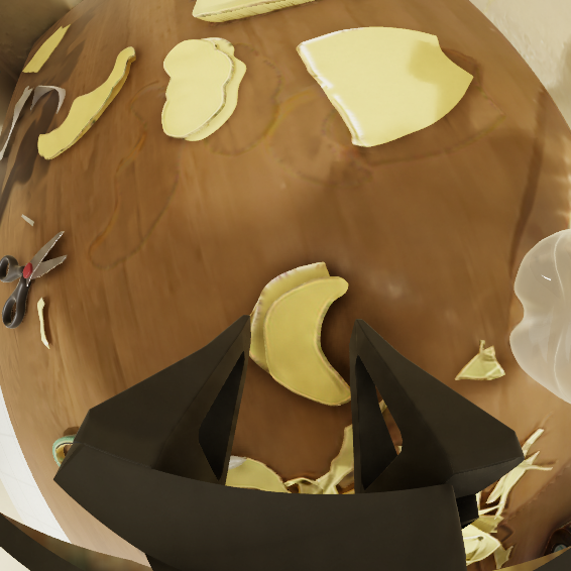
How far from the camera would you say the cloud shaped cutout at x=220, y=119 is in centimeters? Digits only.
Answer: 15.2
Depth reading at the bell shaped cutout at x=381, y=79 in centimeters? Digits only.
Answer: 13.4
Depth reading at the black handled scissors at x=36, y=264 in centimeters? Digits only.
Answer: 17.4
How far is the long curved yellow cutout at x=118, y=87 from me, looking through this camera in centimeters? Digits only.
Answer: 17.5
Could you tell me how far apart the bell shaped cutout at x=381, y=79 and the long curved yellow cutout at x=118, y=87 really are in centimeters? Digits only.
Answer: 21.0
